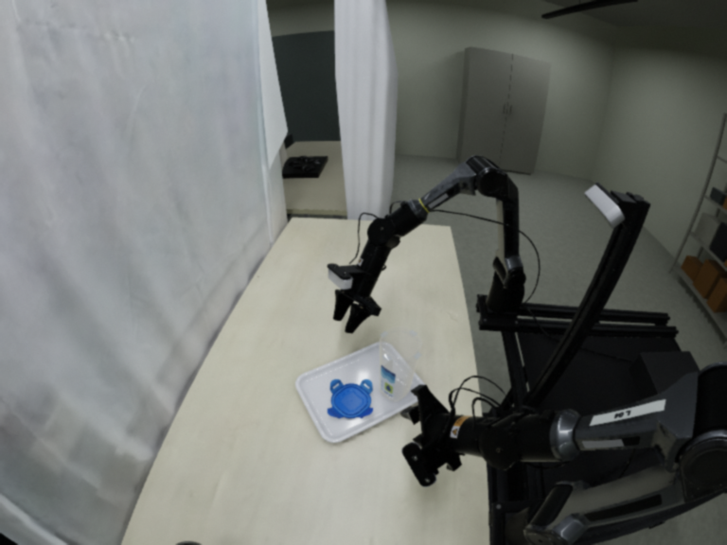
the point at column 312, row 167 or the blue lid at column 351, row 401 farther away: point at column 312, row 167
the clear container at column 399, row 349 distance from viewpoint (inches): 25.5
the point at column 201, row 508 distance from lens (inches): 17.1
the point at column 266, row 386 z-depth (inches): 27.0
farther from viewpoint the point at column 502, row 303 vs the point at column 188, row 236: point at column 502, row 303
